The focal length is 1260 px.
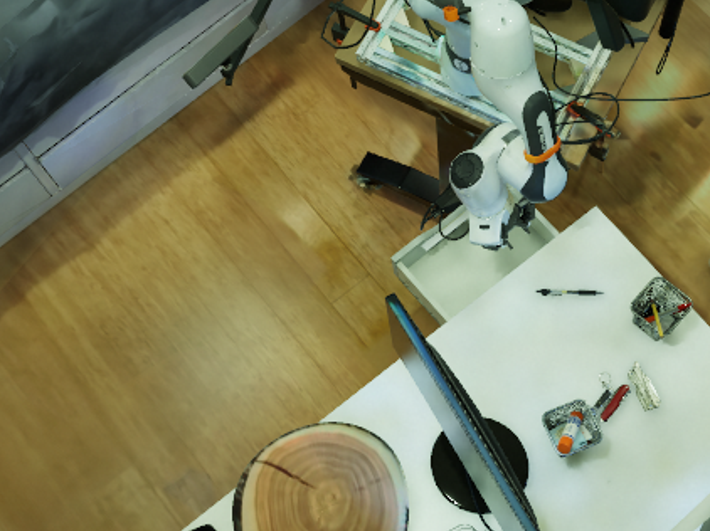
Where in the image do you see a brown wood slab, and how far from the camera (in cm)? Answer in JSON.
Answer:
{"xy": [296, 511], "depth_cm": 248.2}

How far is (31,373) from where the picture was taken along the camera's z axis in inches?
137.38

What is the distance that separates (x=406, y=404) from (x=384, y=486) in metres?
0.203

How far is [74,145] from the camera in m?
3.480

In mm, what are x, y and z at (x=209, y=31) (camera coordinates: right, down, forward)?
(-405, -653, 3519)

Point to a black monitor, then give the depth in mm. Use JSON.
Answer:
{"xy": [488, 478], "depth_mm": 2177}

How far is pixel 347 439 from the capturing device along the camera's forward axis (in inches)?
99.63

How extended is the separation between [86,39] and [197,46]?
1.451ft

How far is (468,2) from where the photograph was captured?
6.886 feet

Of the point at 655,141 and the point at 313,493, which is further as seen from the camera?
the point at 655,141

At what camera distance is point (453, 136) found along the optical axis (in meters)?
2.946

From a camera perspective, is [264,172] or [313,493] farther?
[264,172]

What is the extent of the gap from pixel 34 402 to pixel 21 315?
262 mm

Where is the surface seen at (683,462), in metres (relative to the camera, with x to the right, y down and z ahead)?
(0.663, 0.399, 2.523)

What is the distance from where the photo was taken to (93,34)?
315.5cm

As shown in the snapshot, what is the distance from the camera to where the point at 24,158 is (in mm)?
3372

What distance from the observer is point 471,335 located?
8.705 ft

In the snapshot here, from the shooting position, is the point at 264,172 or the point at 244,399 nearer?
the point at 244,399

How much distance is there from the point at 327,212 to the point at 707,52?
3.915 feet
